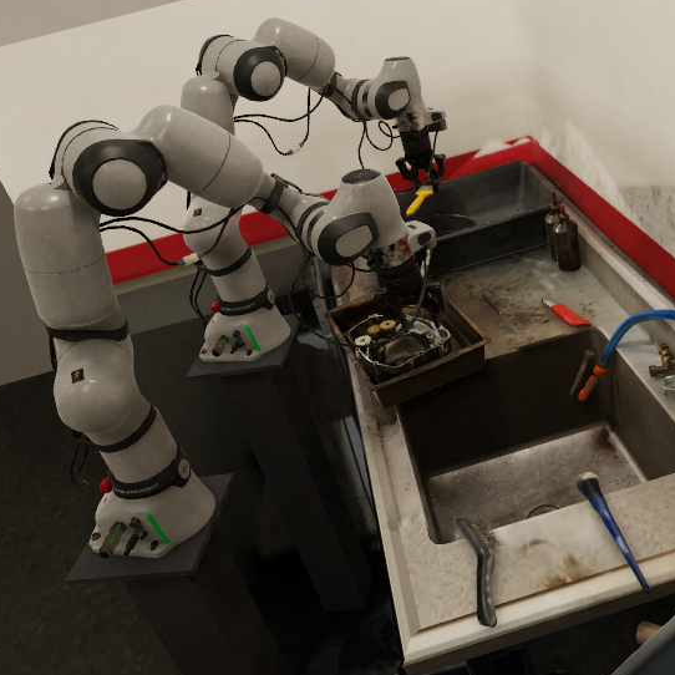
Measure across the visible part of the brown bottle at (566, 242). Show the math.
Actual span ≈ 13.3 cm
Opposite edges: (564, 221), (571, 271)
Apparent span = √((571 - 564)² + (271 - 221)²) = 50 px
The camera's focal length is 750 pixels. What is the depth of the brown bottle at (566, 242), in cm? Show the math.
Distance = focal length × actual span / apparent span = 750 × 13.3 / 50 = 199.5 cm
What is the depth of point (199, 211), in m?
1.569
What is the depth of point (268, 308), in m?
1.768
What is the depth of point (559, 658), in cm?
201.7
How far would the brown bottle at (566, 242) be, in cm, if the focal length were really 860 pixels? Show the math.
Distance = focal length × actual span / apparent span = 860 × 13.3 / 50 = 228.8 cm
